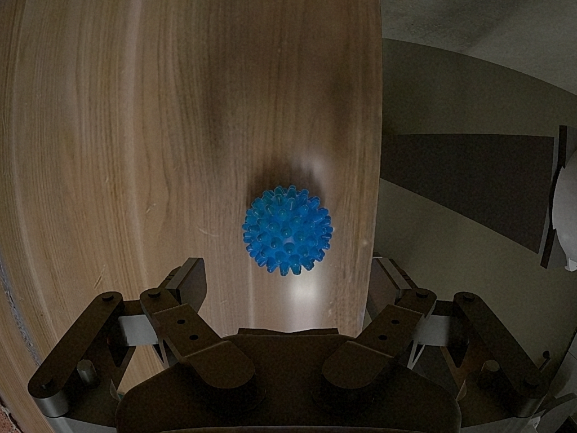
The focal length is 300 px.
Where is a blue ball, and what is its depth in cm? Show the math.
Position in the image: (270, 233)
Endpoints: (254, 259), (319, 202)
Apparent size = √((319 - 254)² + (259 - 202)²) = 86 px
True size ≈ 6.1 cm
Depth = focal length × true size / apparent size = 300 × 6.1 / 86 = 21.3 cm
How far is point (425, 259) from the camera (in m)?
1.20
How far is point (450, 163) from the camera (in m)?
0.49
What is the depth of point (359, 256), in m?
0.26
